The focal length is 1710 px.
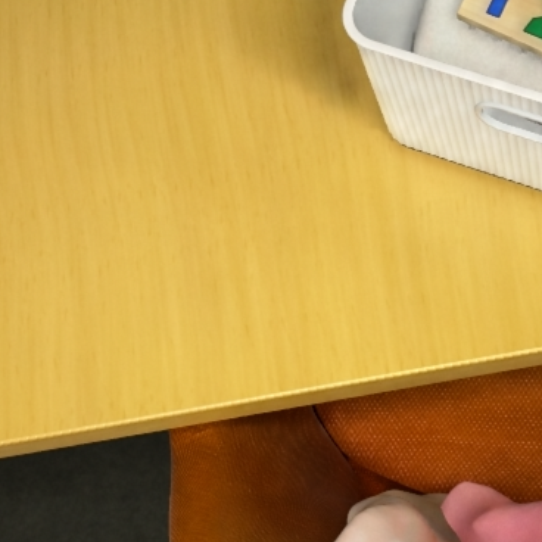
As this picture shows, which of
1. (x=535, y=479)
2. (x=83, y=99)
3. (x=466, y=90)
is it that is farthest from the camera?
(x=535, y=479)

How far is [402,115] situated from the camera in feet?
3.701

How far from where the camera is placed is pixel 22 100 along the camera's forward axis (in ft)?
4.102

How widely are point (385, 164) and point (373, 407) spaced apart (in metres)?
0.319

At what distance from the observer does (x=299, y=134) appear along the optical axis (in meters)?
1.203

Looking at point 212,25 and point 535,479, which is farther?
point 535,479

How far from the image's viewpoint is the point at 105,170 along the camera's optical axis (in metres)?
1.218

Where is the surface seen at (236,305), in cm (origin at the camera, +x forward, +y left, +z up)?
(116.3, 2.4, -2.4)

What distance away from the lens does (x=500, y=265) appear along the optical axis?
1142mm

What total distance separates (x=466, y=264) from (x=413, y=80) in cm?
14.7

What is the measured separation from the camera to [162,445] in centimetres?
192.5

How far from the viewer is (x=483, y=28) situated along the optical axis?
114.3cm

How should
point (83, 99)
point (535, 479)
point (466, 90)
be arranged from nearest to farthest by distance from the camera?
point (466, 90), point (83, 99), point (535, 479)

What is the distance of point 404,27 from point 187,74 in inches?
6.71

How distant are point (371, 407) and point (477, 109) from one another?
1.447 ft

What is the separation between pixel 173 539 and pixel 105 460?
81.8cm

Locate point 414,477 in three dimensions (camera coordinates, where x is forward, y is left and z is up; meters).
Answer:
(1.395, -0.118, -0.169)

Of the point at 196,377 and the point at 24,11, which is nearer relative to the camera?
the point at 196,377

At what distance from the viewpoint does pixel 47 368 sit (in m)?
1.168

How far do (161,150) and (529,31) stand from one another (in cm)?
27.3

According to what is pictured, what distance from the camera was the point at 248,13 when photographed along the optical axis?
124.6cm

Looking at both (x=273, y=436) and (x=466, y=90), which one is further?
(x=273, y=436)

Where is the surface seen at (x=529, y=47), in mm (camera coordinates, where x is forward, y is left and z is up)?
(1135, -171, 148)
